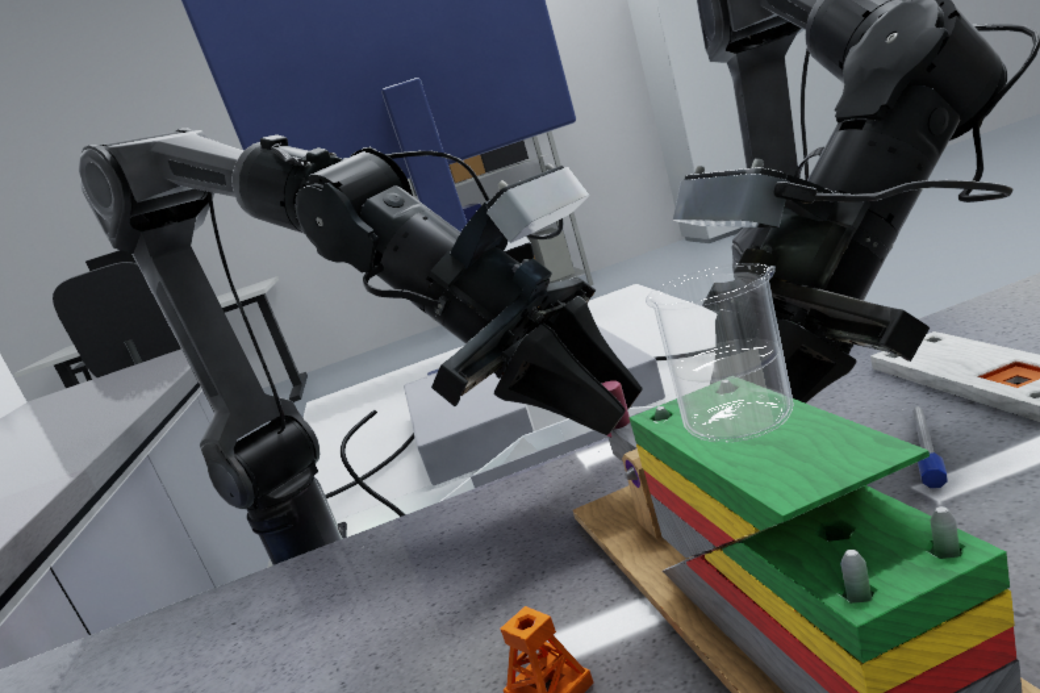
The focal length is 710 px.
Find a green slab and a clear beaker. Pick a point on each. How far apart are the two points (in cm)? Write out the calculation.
Green slab: pixel (764, 487), depth ≈ 24.1 cm
Clear beaker: pixel (748, 364), depth ≈ 26.0 cm
Offset across the image ≈ 4.2 cm
Depth offset = 26.0 − 24.1 = 1.9 cm
Straight-line distance = √(offset across the image² + depth offset²) = √(4.2² + 1.9²) = 4.6 cm
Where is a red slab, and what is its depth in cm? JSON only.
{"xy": [961, 666], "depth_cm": 22.4}
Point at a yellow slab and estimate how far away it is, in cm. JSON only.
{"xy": [871, 680], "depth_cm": 21.4}
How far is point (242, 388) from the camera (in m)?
0.684
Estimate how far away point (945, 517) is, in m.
0.220
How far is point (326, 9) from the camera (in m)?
1.005
